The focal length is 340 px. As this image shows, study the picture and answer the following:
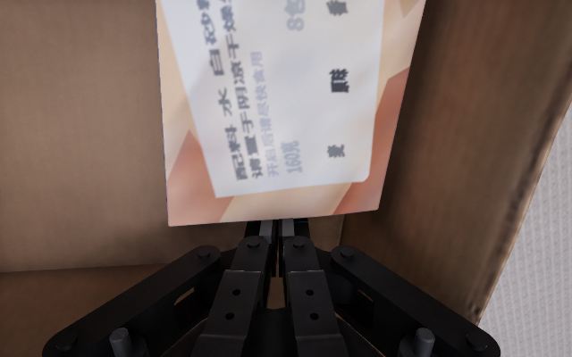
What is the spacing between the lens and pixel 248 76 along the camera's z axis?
0.122 meters

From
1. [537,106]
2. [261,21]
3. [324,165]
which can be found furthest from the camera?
[324,165]

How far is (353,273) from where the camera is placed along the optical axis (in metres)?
0.117

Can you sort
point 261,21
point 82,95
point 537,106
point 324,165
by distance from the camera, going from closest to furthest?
1. point 537,106
2. point 261,21
3. point 324,165
4. point 82,95

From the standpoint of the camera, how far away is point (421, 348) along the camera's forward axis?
0.310 ft

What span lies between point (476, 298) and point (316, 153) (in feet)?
0.253

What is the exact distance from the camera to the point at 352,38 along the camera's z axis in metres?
0.123

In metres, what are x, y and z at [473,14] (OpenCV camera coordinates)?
(0.065, -0.057, 0.116)

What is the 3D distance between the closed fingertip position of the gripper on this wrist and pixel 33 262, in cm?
15.2

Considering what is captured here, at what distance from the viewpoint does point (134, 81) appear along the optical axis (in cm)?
17.1

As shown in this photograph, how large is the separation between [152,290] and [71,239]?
0.398 ft

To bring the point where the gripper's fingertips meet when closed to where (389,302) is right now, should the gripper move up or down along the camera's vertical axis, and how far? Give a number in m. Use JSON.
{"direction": "down", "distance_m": 0.019}

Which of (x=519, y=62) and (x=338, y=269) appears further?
(x=338, y=269)

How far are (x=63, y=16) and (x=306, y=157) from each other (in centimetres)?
13.0

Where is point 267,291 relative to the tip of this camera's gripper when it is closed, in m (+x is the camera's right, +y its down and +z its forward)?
(-0.003, 0.025, -0.034)

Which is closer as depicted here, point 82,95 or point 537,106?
point 537,106

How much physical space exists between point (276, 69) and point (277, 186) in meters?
0.048

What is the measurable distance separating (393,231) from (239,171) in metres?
0.081

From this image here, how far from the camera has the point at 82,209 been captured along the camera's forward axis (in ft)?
0.631

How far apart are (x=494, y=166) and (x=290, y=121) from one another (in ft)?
0.235

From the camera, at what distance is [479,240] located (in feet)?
0.369

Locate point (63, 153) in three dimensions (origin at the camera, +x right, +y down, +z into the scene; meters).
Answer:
(-0.118, -0.013, 0.179)

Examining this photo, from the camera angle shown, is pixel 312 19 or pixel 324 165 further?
pixel 324 165

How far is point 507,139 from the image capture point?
103 mm

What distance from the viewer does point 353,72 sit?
0.422ft

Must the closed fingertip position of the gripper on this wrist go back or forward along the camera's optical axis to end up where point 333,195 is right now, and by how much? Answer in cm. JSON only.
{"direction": "back", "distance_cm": 2.0}

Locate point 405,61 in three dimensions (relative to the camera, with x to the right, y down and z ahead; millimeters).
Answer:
(46, -45, 130)
